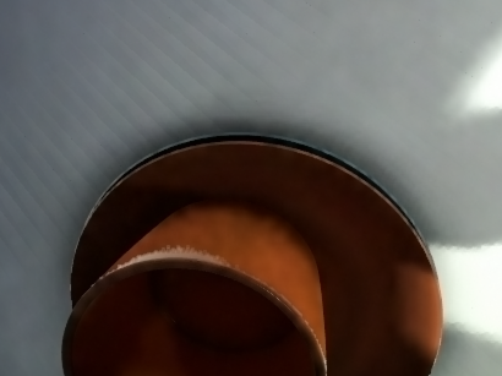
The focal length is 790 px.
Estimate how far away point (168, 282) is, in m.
0.21
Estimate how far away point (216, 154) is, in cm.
18.9
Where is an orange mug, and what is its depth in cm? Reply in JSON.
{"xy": [203, 276], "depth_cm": 20.6}
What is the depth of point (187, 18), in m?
0.19
